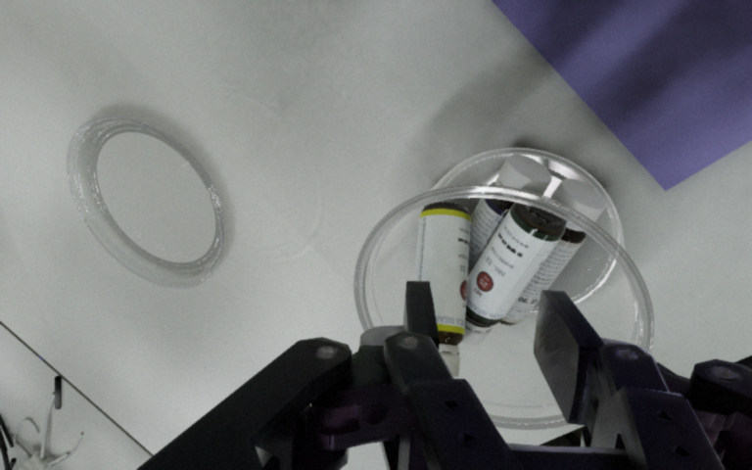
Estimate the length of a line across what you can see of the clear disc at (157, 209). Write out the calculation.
True size ≈ 12.2 cm
Edges: (77, 129), (217, 269)
Size in pixels = √((217 − 77)² + (269 − 129)²) = 198 px
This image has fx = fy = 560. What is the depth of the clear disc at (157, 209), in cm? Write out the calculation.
Distance from the camera = focal length × true size / size in pixels = 560 × 12.2 / 198 = 34.5 cm
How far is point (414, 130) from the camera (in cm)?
27.2
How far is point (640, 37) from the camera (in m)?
0.215
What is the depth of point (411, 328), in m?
0.136
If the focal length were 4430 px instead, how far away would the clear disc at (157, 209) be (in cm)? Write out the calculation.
Distance from the camera = focal length × true size / size in pixels = 4430 × 12.2 / 198 = 273.0 cm
